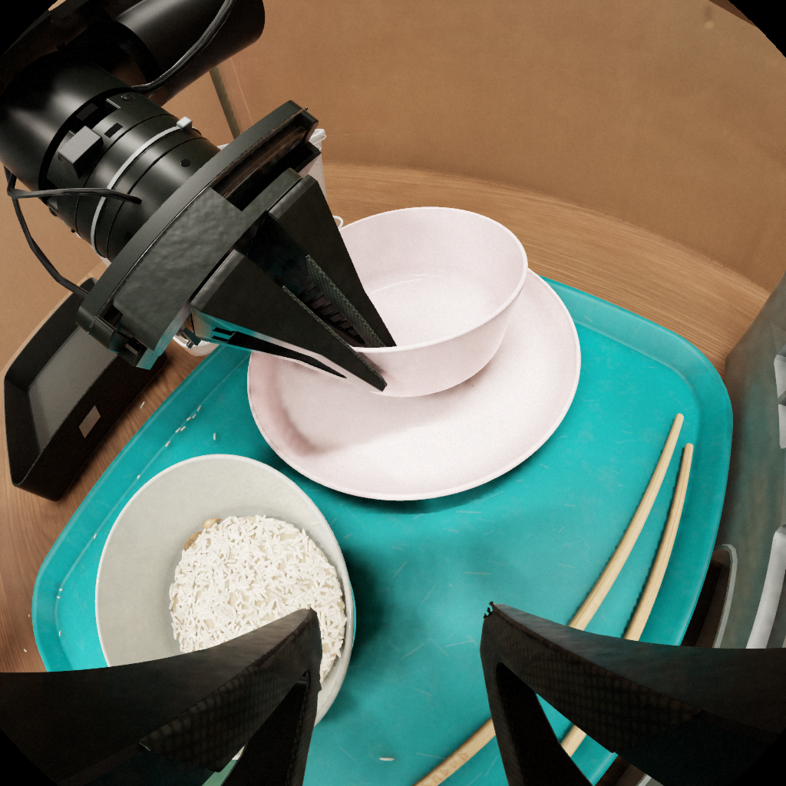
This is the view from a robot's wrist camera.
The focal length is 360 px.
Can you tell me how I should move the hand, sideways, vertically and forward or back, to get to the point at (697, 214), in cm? 28.5 cm right; 22.8 cm up; 14.9 cm forward.
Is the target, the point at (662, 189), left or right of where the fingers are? Right.
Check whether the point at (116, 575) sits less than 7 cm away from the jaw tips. No.
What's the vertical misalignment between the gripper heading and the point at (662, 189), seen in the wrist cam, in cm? 25.1 cm up.
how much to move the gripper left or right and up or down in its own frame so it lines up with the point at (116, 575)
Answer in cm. 12.7 cm left; 2.5 cm down.
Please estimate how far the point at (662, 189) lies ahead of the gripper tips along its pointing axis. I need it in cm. 15.9 cm.
